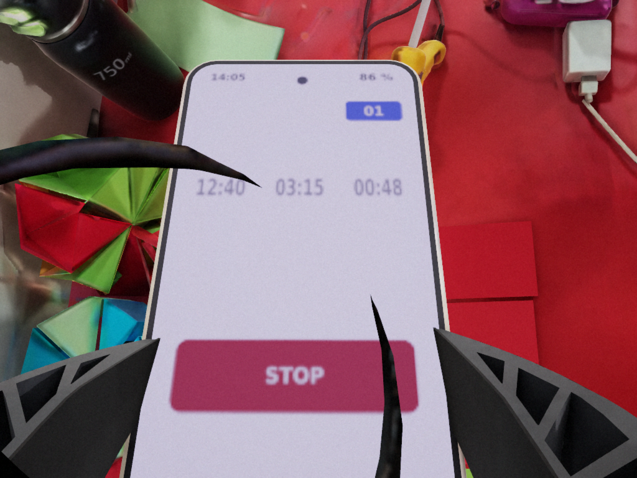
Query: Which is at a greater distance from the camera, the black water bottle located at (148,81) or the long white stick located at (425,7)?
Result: The black water bottle
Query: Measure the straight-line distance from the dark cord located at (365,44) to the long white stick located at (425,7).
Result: About 12.1 centimetres
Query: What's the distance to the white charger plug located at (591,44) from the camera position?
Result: About 52.3 centimetres
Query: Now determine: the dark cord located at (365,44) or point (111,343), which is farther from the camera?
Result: The dark cord located at (365,44)
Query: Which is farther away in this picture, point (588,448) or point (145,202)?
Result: Point (145,202)
